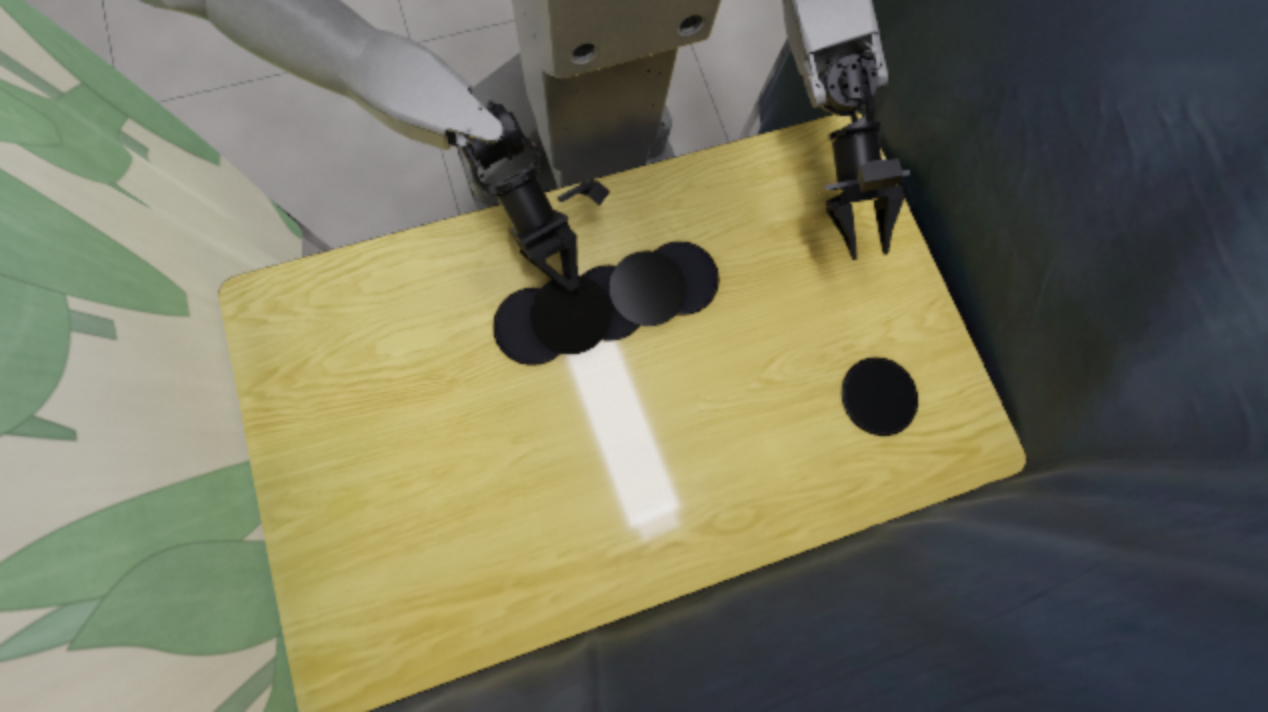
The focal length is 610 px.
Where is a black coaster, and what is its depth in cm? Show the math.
Pixel: (649, 303)
Edges: (608, 288), (685, 288)
Size in the image = 685 - 608 = 77 px
Real size ~ 11.3 cm
Depth = focal length * real size / size in the image = 610 * 11.3 / 77 = 89.5 cm
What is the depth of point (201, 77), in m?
1.709
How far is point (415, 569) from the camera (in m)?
0.792
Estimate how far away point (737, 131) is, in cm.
179.0
